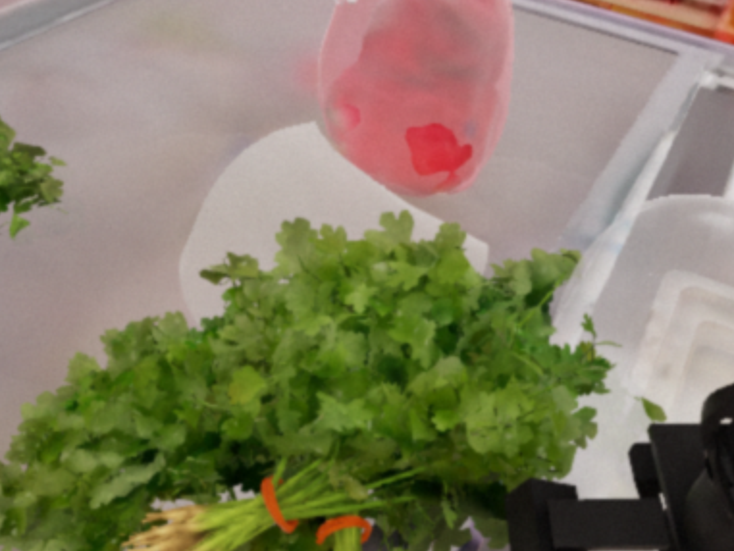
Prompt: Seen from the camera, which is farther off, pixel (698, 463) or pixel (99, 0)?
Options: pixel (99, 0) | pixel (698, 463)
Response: pixel (99, 0)

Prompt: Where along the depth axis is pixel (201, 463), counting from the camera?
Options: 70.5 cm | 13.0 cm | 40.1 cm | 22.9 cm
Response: 40.1 cm

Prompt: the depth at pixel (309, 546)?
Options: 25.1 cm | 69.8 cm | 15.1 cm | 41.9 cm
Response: 41.9 cm

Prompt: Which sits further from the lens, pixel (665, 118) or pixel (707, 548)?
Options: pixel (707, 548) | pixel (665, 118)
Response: pixel (665, 118)

